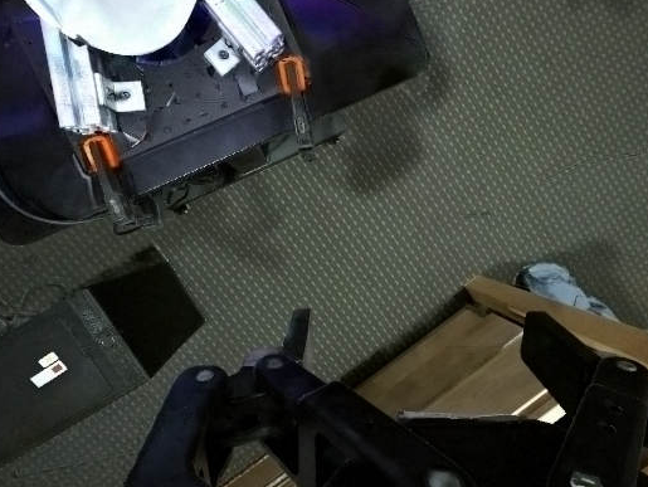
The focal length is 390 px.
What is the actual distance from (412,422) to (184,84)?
503mm

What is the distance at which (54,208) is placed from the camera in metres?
0.50

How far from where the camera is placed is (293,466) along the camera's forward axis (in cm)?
10.3

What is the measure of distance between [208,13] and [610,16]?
56.33 inches

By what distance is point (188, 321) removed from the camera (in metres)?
1.14

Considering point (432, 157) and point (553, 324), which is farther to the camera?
point (432, 157)

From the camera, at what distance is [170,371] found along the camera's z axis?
4.176ft

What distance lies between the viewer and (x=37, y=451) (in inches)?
49.88

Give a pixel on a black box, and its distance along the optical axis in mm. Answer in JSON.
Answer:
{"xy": [81, 365], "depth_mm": 801}

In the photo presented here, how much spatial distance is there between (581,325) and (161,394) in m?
1.22

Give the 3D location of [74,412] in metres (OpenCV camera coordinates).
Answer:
(-0.517, 0.352, 0.806)

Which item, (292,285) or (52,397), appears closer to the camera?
(52,397)

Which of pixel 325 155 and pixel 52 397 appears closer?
pixel 52 397

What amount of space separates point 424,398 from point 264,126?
70.4 centimetres

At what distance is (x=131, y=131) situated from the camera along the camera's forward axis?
1.605 feet

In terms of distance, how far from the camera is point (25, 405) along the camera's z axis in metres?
0.80

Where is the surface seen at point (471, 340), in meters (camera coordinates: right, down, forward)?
(0.375, 0.248, 0.962)

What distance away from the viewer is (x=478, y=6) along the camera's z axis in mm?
1251
